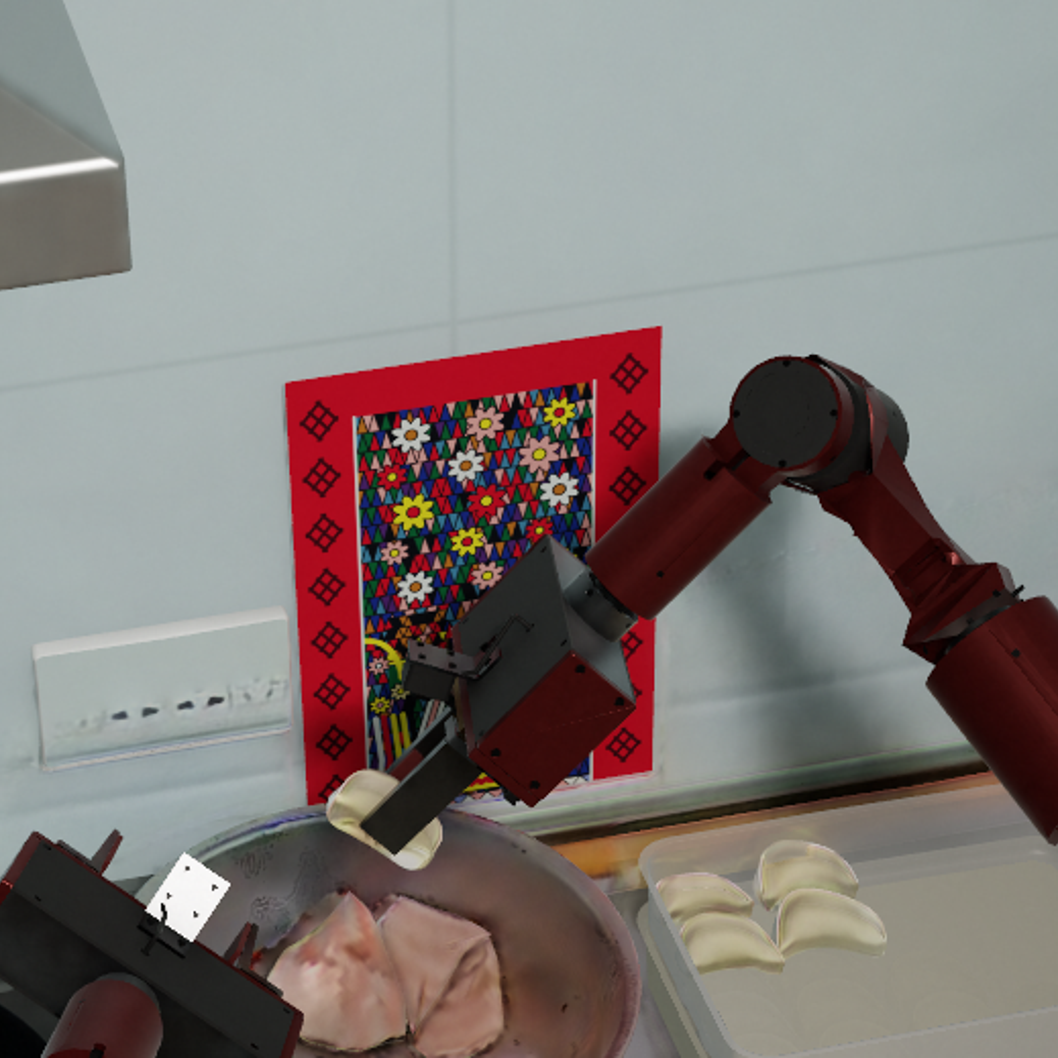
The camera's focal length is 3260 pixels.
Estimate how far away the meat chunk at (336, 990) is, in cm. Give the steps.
Real size ≈ 7.8 cm
Edges: (314, 928), (358, 1051)
Size in the image = √((358 - 314)² + (1051 - 928)²) = 131 px
Distance from the camera = focal length · real size / size in the image = 3260 · 7.8 / 131 = 194.1 cm
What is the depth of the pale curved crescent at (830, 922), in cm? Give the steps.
Real size ≈ 6.3 cm
Edges: (772, 924), (882, 922)
Size in the image = √((882 - 772)² + (924 - 922)²) = 110 px
Distance from the camera = focal length · real size / size in the image = 3260 · 6.3 / 110 = 186.7 cm
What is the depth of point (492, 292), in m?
1.864
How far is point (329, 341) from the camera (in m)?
1.864
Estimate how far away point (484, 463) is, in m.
1.919
